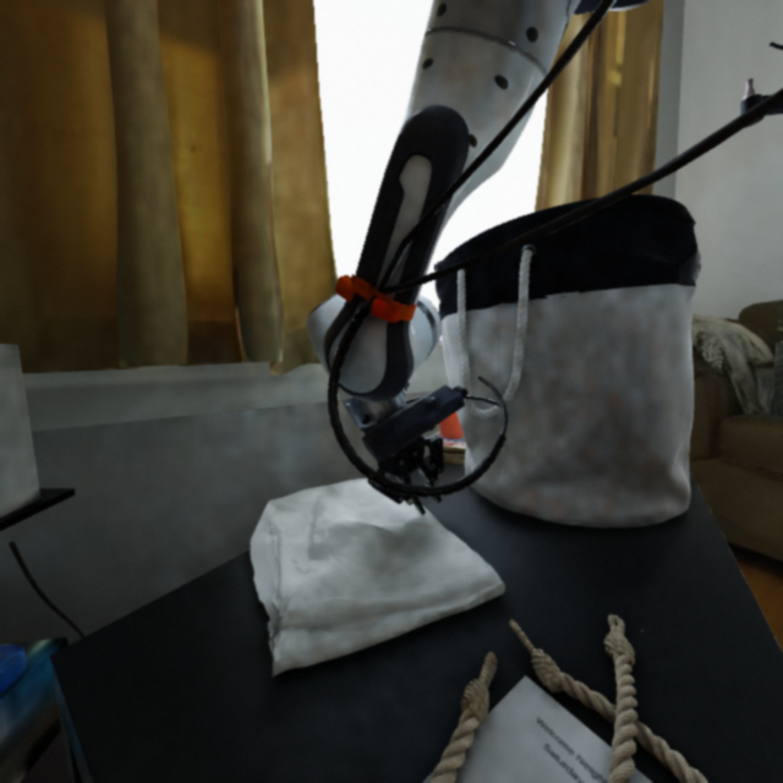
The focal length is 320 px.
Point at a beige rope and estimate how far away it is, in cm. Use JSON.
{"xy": [623, 737], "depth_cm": 20.5}
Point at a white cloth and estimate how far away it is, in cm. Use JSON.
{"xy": [339, 576], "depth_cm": 38.2}
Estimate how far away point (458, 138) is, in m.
0.240
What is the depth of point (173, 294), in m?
0.456
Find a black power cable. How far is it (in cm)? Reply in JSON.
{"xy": [50, 603], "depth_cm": 50.9}
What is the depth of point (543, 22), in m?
0.232
